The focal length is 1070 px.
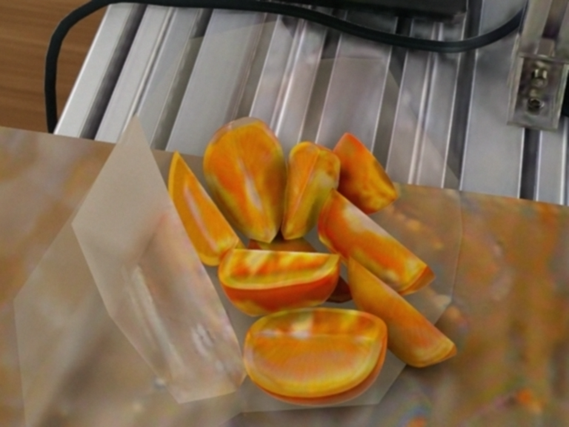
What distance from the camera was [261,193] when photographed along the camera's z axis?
53.6 centimetres

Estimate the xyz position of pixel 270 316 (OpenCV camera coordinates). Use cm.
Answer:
(-0.7, 4.8, 49.6)

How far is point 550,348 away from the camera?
516 millimetres

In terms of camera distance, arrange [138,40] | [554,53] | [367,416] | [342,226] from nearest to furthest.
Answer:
[367,416] < [342,226] < [554,53] < [138,40]

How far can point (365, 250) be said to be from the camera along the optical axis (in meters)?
0.52

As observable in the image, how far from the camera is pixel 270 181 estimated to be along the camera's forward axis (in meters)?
0.55

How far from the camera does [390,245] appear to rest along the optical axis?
1.686ft

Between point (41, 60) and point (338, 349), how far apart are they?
50.57 inches

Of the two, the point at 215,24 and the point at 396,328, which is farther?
the point at 215,24

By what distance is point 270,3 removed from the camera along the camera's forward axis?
645mm

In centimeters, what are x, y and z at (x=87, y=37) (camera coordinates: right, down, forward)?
(-31.1, -27.8, 169.0)

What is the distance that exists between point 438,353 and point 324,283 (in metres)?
0.06

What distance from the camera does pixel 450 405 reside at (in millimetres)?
497

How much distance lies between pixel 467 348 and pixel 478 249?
0.194 feet

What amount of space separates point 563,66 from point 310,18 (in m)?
0.15

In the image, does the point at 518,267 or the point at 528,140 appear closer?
the point at 518,267

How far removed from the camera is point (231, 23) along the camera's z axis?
2.116 ft

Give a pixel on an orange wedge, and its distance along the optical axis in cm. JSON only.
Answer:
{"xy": [239, 170], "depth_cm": 53.8}
